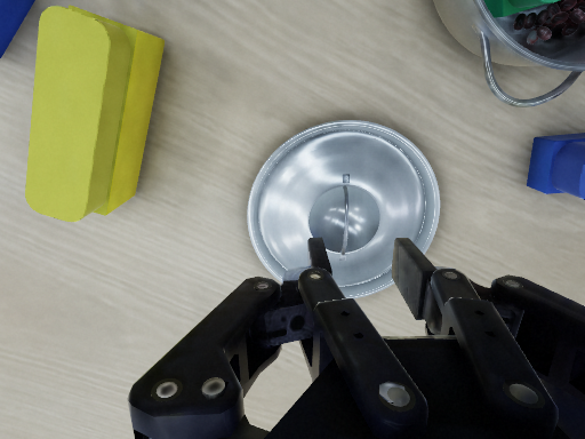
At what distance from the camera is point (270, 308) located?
0.367ft

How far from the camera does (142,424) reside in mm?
73

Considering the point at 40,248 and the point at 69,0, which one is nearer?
the point at 69,0

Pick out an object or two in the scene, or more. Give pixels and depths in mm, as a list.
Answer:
- dark red food (526,23): 187 mm
- yellow toy block (82,53): 143 mm

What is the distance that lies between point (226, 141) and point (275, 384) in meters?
0.193

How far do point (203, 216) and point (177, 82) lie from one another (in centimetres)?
8.2

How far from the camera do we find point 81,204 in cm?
16.6

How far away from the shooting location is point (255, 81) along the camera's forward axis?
0.662ft

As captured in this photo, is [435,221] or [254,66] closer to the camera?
[254,66]

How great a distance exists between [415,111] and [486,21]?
0.222ft

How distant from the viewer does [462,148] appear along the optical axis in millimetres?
216

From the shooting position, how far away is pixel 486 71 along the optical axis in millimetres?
160

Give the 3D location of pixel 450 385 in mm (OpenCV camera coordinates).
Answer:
(35, 37, 79)

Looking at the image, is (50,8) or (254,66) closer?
(50,8)

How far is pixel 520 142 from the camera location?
0.215 metres

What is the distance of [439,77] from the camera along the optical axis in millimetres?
202

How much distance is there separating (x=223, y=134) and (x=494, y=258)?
20.0cm

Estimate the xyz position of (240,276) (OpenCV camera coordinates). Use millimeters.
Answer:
(-36, 40, 246)
